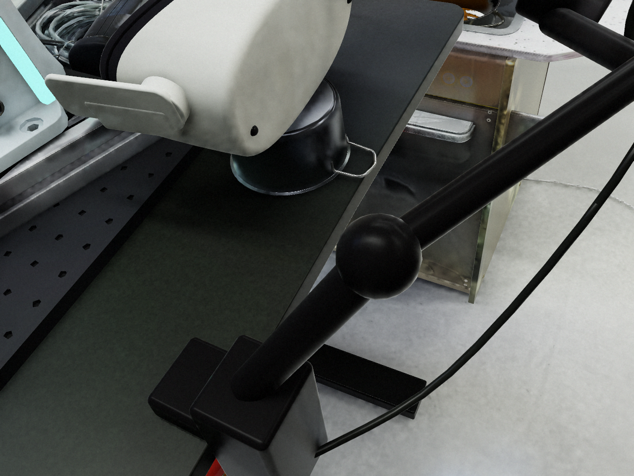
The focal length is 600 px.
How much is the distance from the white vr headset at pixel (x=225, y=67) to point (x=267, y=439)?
18.8 cm
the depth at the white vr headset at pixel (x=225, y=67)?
31.4 cm
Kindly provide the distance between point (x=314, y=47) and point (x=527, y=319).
92.0 cm
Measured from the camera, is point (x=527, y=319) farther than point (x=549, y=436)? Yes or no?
yes
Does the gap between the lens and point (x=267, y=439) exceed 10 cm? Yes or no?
yes
